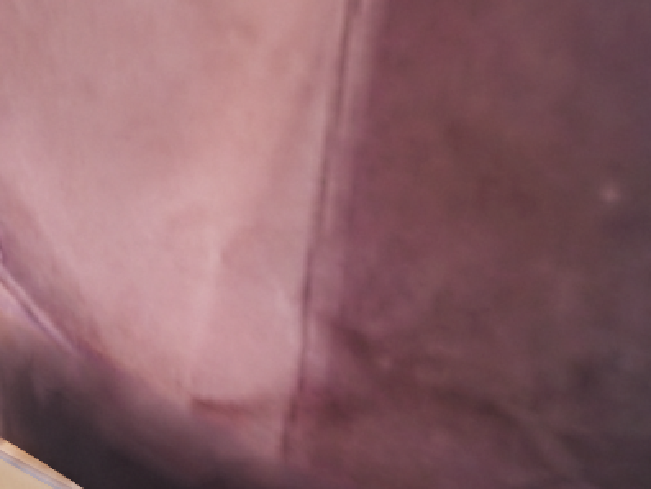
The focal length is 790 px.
does point 69,279 sit closer to the lens than point 220,261 does No
Need to know if point 225,189 is further from the camera than point 151,448. No
Not the pixel distance, the real one: how far is point 151,448 from point 220,261 in inches? Just about 2.7 in.
How far back from the lens is point 494,350 in inches? Looks like 5.7 in.
